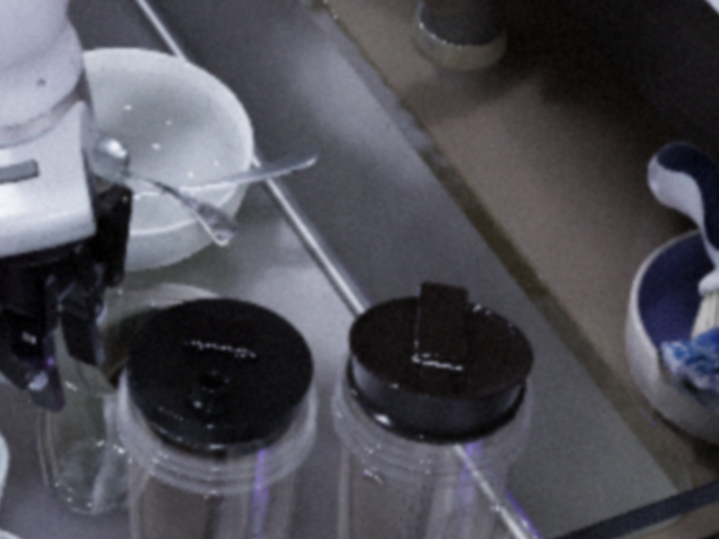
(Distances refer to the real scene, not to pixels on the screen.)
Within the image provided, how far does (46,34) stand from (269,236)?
480mm

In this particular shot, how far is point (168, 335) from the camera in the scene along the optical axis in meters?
1.305

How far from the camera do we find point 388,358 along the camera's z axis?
131.2 cm

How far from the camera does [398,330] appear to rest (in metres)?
1.329

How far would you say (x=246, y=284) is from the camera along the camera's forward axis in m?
1.626

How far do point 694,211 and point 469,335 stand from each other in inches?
5.33

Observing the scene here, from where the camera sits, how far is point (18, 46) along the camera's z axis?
1176 mm

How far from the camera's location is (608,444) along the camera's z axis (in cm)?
139.4

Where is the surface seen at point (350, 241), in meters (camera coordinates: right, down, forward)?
(-0.006, -0.017, 1.610)

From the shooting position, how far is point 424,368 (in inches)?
51.30

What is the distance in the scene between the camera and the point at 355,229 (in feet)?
5.249

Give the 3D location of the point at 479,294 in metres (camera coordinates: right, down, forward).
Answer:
(0.069, 0.015, 1.481)

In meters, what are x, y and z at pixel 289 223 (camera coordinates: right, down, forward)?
(-0.045, -0.029, 1.652)

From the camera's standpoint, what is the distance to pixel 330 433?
154.3 cm
